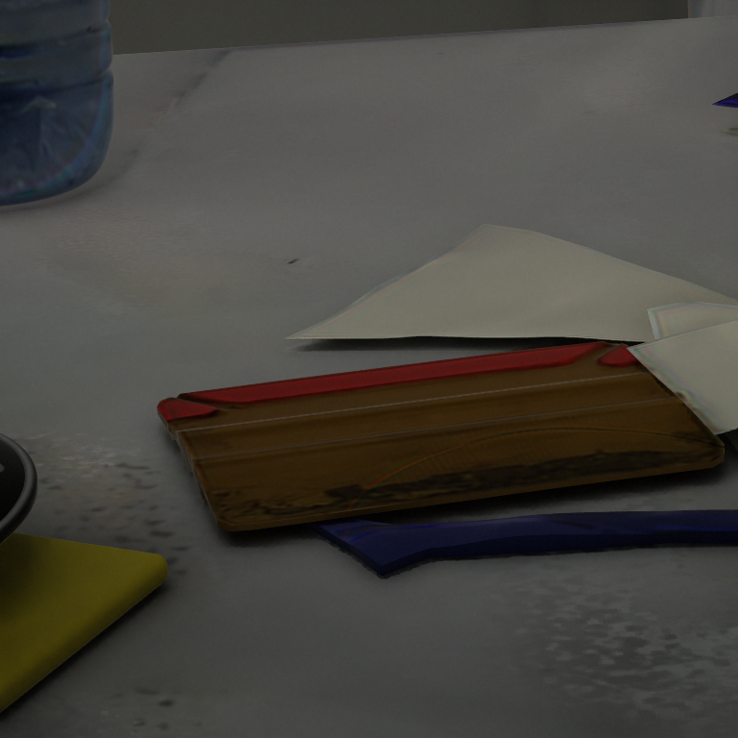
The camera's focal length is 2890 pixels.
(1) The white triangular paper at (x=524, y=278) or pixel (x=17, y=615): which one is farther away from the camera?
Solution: Probably the white triangular paper at (x=524, y=278).
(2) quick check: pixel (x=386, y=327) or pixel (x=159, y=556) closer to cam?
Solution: Pixel (x=159, y=556) is in front.
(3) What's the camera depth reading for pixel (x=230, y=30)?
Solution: 2.132 m, roughly.
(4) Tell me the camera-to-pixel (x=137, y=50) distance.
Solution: That's 2.131 m.
